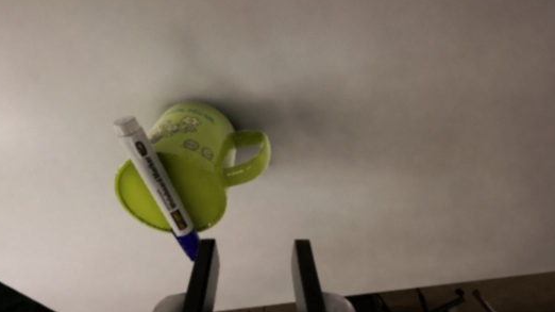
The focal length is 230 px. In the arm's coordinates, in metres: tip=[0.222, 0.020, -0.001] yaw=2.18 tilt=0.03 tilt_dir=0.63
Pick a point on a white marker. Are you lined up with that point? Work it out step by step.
White marker: at (177, 217)
Spot straight below the gripper: (256, 159)
Error right in the image ≈ -0.059 m
Error up in the image ≈ -0.028 m
Image right, in the arm's axes = (cos(yaw), sin(yaw)) = (cos(2.18), sin(2.18)) = (-0.572, 0.820)
Image up, in the arm's axes = (-sin(yaw), cos(yaw)) = (-0.820, -0.572)
Move = error right × image right + error up × image up = -0.059 × (-0.572, 0.820) + (-0.028) × (-0.820, -0.572) = (0.057, -0.032) m
Target = tip + move = (0.222, 0.020) + (0.057, -0.032) = (0.279, -0.012) m
Length of the move = √(0.057² + (-0.032)²) = 0.065 m
Lined up (within 0.02 m)? 0.065 ≥ 0.02, so no
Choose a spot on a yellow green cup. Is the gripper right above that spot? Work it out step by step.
Yellow green cup: at (198, 133)
Spot straight below the gripper: (256, 159)
Error right in the image ≈ -0.046 m
Error up in the image ≈ 0.016 m
Image right, in the arm's axes = (cos(yaw), sin(yaw)) = (cos(2.18), sin(2.18)) = (-0.572, 0.820)
Image up, in the arm's axes = (-sin(yaw), cos(yaw)) = (-0.820, -0.572)
Move = error right × image right + error up × image up = -0.046 × (-0.572, 0.820) + 0.016 × (-0.820, -0.572) = (0.013, -0.047) m
Target = tip + move = (0.222, 0.020) + (0.013, -0.047) = (0.235, -0.027) m
Length of the move = √(0.013² + (-0.047)²) = 0.049 m
Lined up (within 0.02 m)? 0.049 ≥ 0.02, so no
